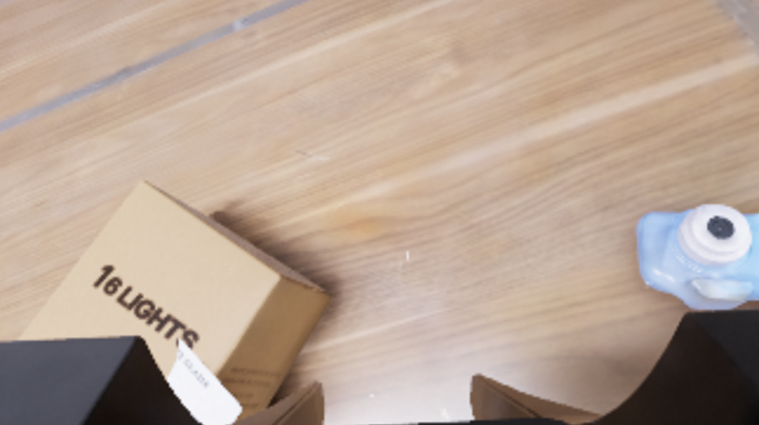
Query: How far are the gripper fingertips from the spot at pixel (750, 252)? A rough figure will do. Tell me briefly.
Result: I'd put it at 26 centimeters.
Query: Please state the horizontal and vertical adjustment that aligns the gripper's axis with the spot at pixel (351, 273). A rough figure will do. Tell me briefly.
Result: Move 2 centimeters left and 12 centimeters down.
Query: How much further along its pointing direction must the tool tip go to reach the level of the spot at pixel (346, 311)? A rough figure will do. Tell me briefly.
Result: Something like 18 centimeters.
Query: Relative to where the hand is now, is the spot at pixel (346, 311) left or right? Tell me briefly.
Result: I'm going with left.
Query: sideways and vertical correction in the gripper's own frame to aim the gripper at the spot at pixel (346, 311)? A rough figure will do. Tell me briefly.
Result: Move the gripper 3 centimeters left and 14 centimeters down.
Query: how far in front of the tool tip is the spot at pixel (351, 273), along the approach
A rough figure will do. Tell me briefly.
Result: The spot at pixel (351, 273): 20 centimeters.
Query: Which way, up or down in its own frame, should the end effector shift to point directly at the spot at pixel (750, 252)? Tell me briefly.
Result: The gripper should go down.
